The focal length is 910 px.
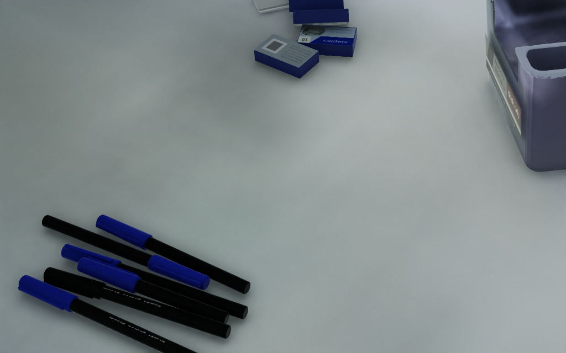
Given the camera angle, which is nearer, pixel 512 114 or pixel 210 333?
pixel 210 333

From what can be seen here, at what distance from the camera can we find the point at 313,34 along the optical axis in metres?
0.828

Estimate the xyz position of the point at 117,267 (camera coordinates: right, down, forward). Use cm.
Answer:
(-11.5, 6.3, 63.3)

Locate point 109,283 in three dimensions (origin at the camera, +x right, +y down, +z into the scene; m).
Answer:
(-0.119, 0.073, 0.627)

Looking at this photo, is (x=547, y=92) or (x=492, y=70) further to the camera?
(x=492, y=70)

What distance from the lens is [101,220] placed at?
67.1 cm

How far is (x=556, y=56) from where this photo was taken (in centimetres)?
65.6

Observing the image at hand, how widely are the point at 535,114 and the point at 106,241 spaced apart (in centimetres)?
32.2

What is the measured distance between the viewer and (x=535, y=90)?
0.642 metres

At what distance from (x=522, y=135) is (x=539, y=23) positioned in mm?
95

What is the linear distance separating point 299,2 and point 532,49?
0.866 feet

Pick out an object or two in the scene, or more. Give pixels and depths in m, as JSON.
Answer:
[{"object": "staple box", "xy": [314, 17], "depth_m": 0.830}, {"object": "black pen", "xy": [173, 315], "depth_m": 0.606}]

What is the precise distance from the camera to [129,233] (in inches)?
25.99

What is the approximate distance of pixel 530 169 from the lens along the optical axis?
70.0 centimetres

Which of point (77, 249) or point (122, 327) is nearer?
point (122, 327)

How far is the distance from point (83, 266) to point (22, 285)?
45 millimetres

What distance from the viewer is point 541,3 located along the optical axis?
708mm

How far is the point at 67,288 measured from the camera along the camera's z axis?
0.630 metres
